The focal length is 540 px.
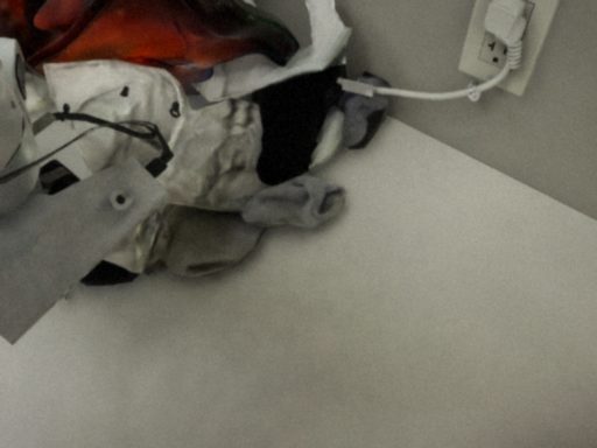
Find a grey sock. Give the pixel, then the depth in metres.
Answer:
(230, 236), 0.529 metres

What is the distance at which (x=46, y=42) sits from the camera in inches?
19.06

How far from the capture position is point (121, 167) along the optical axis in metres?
0.35

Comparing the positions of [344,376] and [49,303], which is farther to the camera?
[344,376]

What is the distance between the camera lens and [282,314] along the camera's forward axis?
49.7cm

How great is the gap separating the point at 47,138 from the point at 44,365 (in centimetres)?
30.0

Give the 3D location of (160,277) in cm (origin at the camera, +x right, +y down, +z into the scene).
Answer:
(-13.6, 5.2, 52.5)

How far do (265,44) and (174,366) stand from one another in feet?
1.00

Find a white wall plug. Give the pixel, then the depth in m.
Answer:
(505, 21), 0.455 m

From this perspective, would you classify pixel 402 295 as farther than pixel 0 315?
Yes

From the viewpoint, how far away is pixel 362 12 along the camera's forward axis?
23.03 inches

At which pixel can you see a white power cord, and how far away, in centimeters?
(353, 86), 56.6 centimeters

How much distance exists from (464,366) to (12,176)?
14.93 inches

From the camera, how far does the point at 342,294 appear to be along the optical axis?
0.51m

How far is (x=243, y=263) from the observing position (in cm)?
53.2

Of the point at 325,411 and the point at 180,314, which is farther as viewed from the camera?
the point at 180,314

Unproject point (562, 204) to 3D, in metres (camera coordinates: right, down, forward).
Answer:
(0.279, -0.020, 0.566)

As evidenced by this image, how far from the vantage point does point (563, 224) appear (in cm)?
55.0

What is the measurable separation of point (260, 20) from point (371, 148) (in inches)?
8.72

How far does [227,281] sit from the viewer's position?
52.0cm
